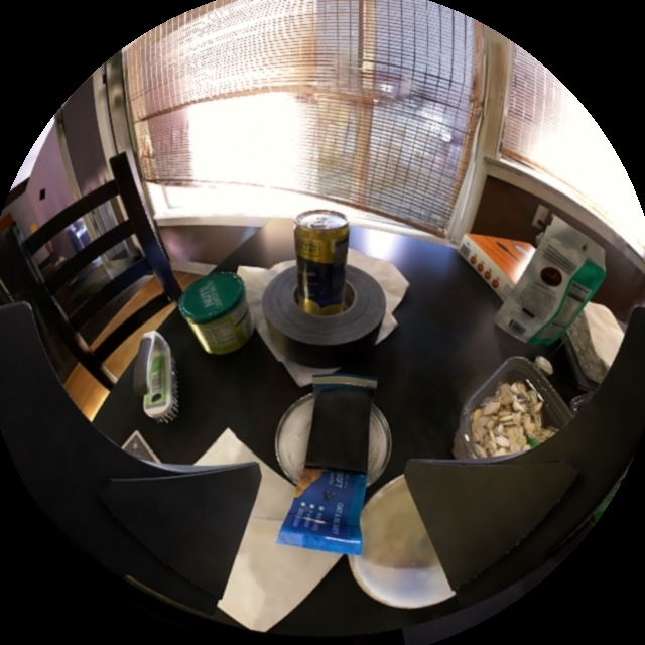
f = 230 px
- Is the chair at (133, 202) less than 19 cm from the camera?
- No.
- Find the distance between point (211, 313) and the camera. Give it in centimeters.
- Roughly 23.5 cm.
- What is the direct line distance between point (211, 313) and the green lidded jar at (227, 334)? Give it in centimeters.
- Roughly 3.5 cm.
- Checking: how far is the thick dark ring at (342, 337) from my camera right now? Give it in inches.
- Roughly 9.5 in.
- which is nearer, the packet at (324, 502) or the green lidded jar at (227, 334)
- The packet.
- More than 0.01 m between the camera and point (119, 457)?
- Yes.
